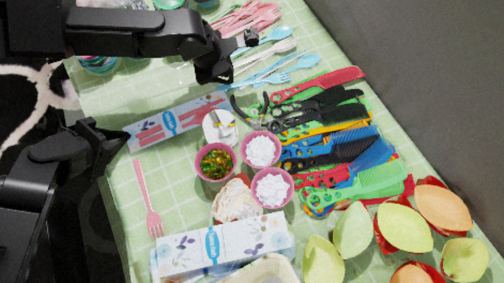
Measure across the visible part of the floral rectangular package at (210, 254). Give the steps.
Actual size ≈ 23.8 cm
Opposite edges: (150, 268), (294, 236)
Apparent size = √((294 - 150)² + (268 - 236)²) = 148 px
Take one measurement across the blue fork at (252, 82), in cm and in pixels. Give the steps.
Actual size ≈ 15.9 cm
Opposite edges: (217, 89), (290, 76)
Apparent size = √((290 - 217)² + (89 - 76)²) = 74 px
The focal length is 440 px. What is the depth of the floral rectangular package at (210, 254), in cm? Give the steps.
Depth = focal length · actual size / apparent size = 440 · 23.8 / 148 = 70.8 cm
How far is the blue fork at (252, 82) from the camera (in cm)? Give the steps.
Depth = focal length · actual size / apparent size = 440 · 15.9 / 74 = 94.5 cm
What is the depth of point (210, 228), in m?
0.730
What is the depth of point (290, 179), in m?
0.780
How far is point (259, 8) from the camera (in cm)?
103.6
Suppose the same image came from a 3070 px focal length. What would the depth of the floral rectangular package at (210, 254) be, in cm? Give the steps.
Depth = focal length · actual size / apparent size = 3070 · 23.8 / 148 = 493.7 cm
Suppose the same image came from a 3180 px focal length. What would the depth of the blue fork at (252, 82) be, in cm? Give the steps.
Depth = focal length · actual size / apparent size = 3180 · 15.9 / 74 = 683.3 cm
